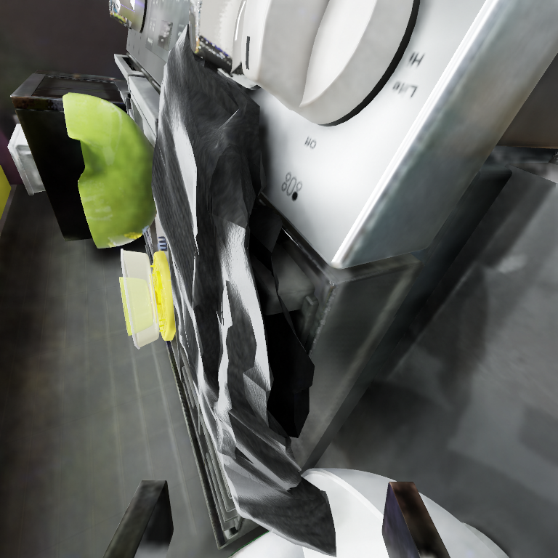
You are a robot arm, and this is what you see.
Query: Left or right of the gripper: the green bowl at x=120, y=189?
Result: Left.
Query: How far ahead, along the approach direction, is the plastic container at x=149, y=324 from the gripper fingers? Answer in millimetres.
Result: 348 mm.
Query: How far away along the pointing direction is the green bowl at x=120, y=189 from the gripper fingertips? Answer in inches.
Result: 10.4 in.
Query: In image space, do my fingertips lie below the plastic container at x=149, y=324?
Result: Yes.
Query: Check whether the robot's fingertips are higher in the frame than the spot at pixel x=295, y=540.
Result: Yes.
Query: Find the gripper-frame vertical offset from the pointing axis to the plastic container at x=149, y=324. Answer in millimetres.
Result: Down by 107 mm.
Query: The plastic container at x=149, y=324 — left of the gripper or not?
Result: Yes.
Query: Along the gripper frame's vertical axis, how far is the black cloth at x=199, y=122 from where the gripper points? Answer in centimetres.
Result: Up by 12.3 cm.
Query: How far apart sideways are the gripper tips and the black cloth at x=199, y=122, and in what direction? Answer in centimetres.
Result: Left by 3.8 cm.
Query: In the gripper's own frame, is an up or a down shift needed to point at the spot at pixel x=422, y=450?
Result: Down.
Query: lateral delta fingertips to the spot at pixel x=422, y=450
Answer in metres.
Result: Right by 0.096 m.
